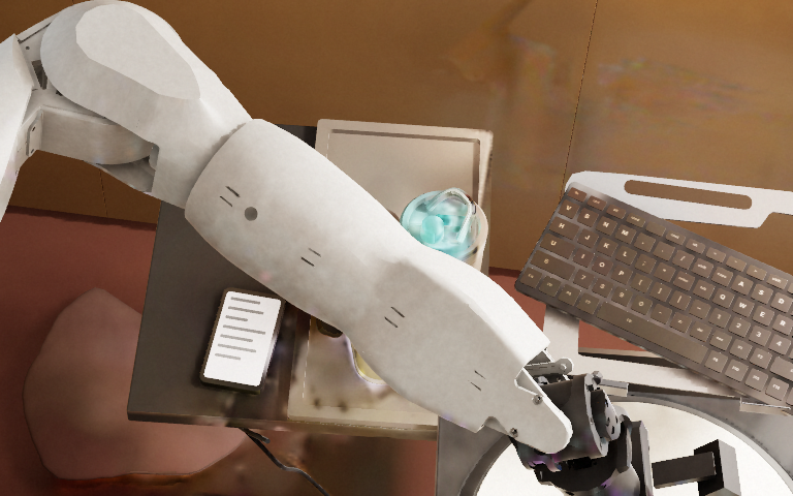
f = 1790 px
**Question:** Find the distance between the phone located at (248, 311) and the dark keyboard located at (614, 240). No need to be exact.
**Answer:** 0.6 meters

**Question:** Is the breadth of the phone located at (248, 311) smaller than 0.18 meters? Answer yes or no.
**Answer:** Yes

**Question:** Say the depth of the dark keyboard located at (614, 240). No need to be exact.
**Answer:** 1.6 meters

